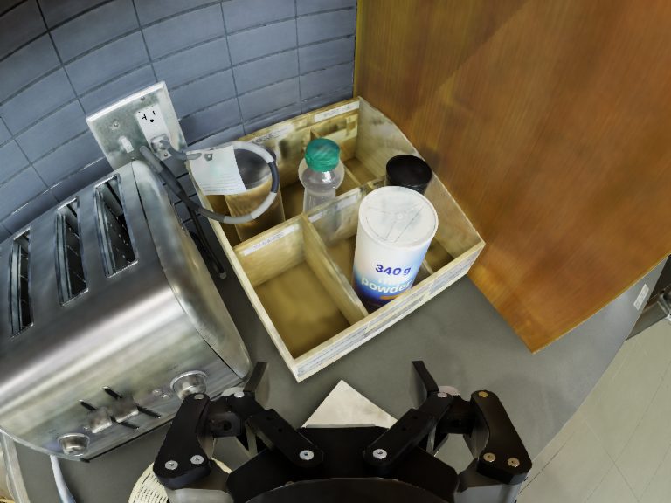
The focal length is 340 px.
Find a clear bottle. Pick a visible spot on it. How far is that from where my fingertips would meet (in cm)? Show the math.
Where the fingertips would meet: pixel (340, 366), depth ≈ 20.7 cm
Clear bottle: pixel (318, 160), depth ≈ 36.4 cm
Ahead = object depth - fingertip depth = 36.4 - 20.7 = 15.7 cm
Right of the fingertips ≈ -2.2 cm
Down from the fingertips ≈ -17.3 cm
Straight-line distance = sqrt(ahead^2 + right^2 + down^2) = sqrt(15.7^2 + (-2.2)^2 + (-17.3)^2) = 23.5 cm
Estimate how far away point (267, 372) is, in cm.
18.8
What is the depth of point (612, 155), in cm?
21.6
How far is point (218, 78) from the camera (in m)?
0.390
